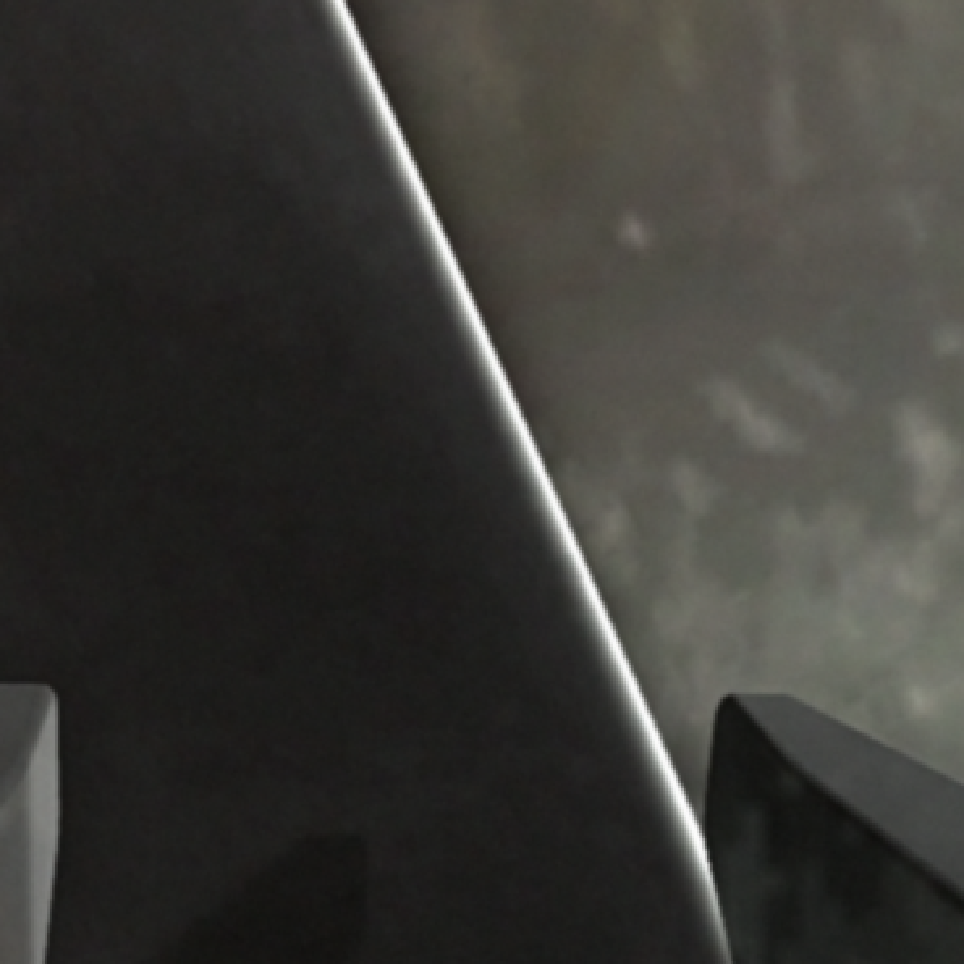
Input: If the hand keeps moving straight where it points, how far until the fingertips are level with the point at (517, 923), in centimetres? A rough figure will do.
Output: 2
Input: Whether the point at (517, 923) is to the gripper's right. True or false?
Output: true
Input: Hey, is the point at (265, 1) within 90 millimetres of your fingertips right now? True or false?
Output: true
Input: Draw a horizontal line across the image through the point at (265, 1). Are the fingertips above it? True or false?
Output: false
